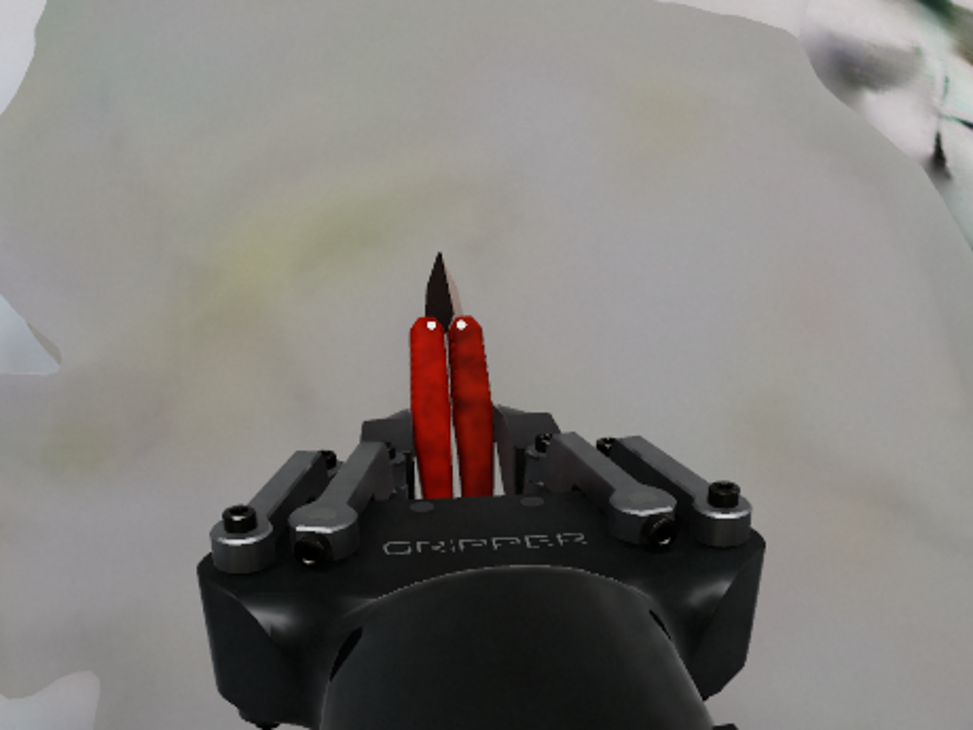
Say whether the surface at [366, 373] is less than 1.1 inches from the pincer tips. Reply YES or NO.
NO

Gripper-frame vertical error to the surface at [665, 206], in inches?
up by 2.3 inches

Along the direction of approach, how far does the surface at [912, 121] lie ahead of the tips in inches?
roughly 6.6 inches

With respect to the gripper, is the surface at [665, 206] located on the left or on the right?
right

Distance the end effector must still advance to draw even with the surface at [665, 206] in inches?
roughly 5.1 inches

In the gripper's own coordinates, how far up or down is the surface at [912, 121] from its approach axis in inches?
up by 4.5 inches

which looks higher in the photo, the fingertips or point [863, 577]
the fingertips

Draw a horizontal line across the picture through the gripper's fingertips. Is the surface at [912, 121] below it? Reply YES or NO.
NO

